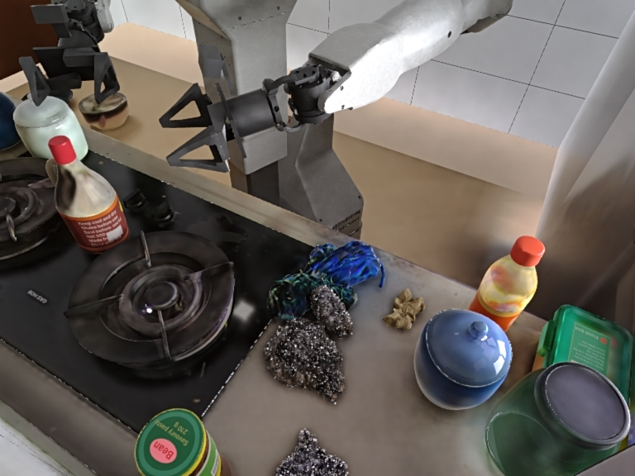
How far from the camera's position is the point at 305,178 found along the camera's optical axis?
140.7 centimetres

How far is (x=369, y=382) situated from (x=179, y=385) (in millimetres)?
277

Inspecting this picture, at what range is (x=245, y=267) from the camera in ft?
2.472

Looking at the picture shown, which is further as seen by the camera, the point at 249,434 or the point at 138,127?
the point at 138,127

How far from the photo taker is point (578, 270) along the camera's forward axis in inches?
40.54

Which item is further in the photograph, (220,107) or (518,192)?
(518,192)

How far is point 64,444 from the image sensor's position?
0.556 meters

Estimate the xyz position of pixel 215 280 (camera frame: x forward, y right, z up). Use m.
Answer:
(0.689, -0.168, -0.070)

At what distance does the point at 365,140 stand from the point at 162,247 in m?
1.792

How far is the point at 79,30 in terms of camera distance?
0.740 metres

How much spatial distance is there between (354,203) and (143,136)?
4.739 ft

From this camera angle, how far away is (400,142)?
2338 mm

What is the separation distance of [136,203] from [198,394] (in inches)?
16.72

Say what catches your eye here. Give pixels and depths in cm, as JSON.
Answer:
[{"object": "blue green rag", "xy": [357, 267], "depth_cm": 72.0}, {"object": "gas burner", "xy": [88, 335], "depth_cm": 60.9}, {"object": "grey steel wool scrubber", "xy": [295, 354], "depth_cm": 61.7}]

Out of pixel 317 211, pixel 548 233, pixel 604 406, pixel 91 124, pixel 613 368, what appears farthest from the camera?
pixel 91 124

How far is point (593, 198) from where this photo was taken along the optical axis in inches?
46.25

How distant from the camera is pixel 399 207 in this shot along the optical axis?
1.982 metres

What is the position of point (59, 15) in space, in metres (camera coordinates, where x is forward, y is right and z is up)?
(0.647, -0.400, 0.345)
